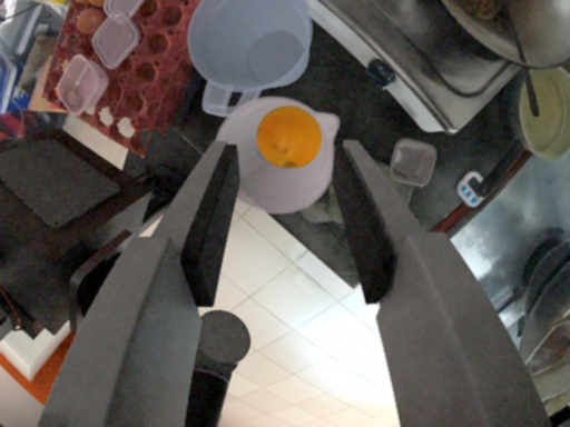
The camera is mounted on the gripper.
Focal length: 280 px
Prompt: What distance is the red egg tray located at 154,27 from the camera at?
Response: about 12.4 inches

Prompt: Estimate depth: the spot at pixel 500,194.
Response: about 19.5 inches

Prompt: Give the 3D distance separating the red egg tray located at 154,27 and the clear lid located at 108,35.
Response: about 3.1 inches

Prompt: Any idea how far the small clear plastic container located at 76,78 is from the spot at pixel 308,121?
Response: about 15.5 inches

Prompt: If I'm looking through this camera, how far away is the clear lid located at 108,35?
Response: about 12.2 inches

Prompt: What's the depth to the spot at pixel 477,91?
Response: about 12.9 inches

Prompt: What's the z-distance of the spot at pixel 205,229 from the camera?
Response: about 1.8 inches

